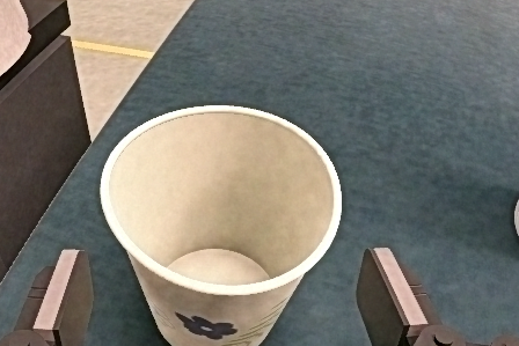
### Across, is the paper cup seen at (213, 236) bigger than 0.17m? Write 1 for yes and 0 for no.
0

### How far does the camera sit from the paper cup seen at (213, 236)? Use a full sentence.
The paper cup seen at (213, 236) lies at roughly 0.226m from the camera.

